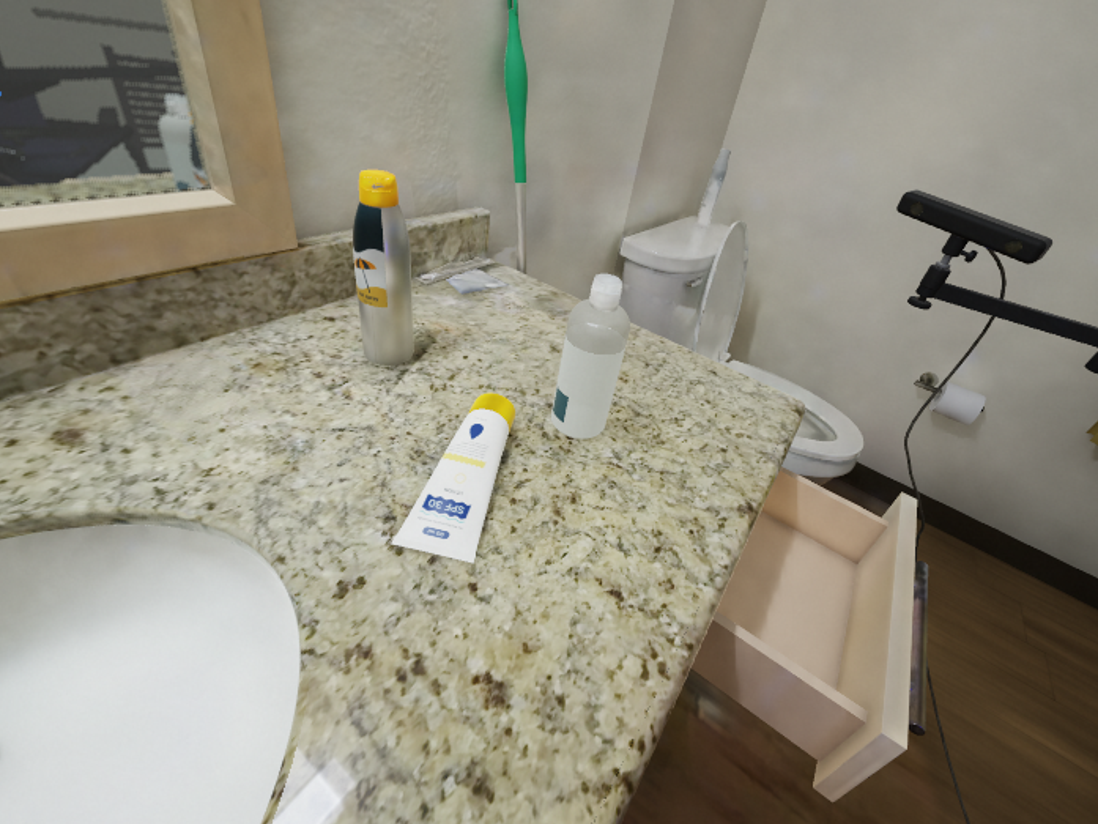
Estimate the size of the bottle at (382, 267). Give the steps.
Physical size ~ 16.4 cm
Endpoints: (380, 208), (386, 365)
Size in the image = sqrt((386 - 380)**2 + (365 - 208)**2) = 157 px
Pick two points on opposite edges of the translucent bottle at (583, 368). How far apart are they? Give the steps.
Physical size ~ 5.3 cm
Endpoints: (560, 364), (617, 376)
Size in the image = sqrt((617 - 560)**2 + (376 - 364)**2) = 58 px
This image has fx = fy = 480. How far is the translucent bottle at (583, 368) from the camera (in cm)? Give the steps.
Distance = focal length * physical size / size in the image = 480 * 5.3 / 58 = 43.9 cm
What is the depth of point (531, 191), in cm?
87.4
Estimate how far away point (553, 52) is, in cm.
77.0
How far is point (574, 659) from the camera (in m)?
0.307
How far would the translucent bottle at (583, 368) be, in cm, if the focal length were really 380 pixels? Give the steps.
Distance = focal length * physical size / size in the image = 380 * 5.3 / 58 = 34.7 cm
